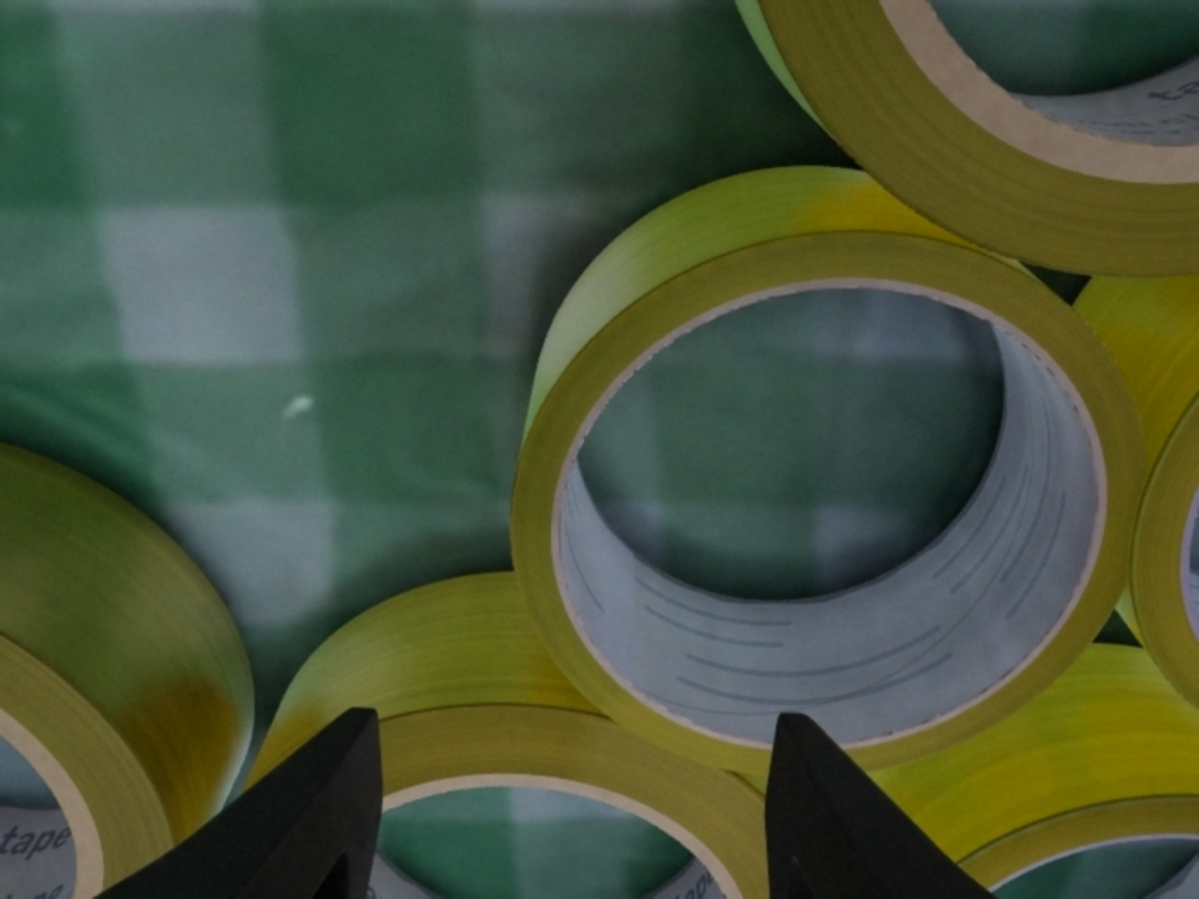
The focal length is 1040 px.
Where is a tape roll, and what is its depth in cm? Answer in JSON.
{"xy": [862, 682], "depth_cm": 17.7}
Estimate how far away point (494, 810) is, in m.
0.230
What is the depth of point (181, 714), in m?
0.183
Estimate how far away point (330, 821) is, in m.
0.093
